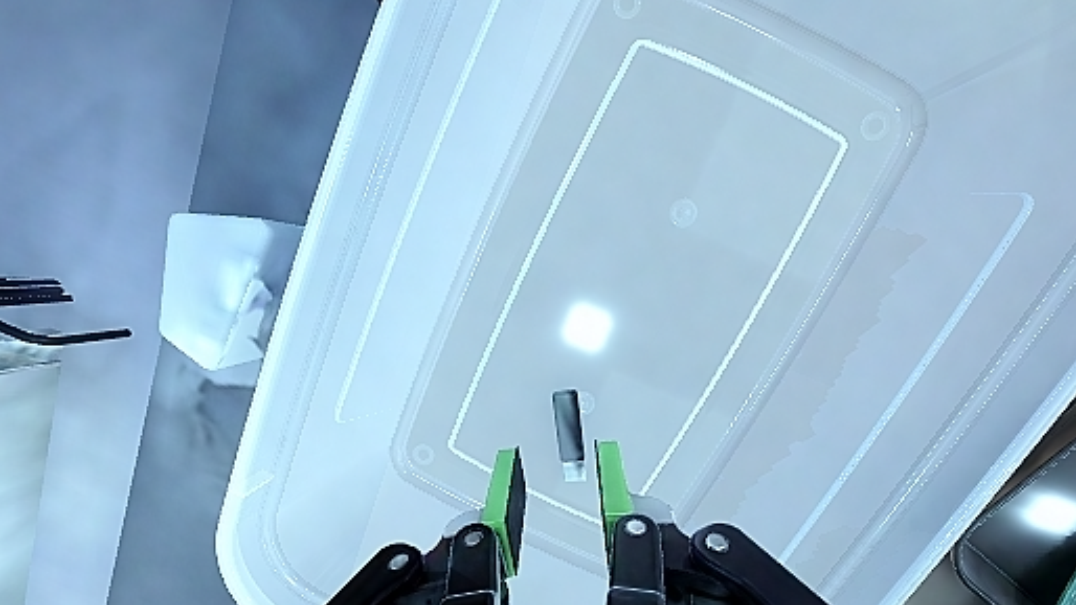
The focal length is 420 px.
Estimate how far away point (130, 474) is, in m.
1.331
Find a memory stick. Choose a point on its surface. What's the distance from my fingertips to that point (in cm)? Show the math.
Where the fingertips would meet: at (560, 474), depth ≈ 15.7 cm
Memory stick: at (570, 444), depth ≈ 23.3 cm
Forward = object depth - fingertip depth = 23.3 - 15.7 = 7.6 cm
Right of the fingertips ≈ 1.0 cm
Down from the fingertips ≈ 0.6 cm
Distance = √(forward² + right² + down²) = √(7.6² + 1.0² + 0.6²) = 7.7 cm
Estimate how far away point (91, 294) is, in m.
1.225
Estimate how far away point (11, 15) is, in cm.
109.5
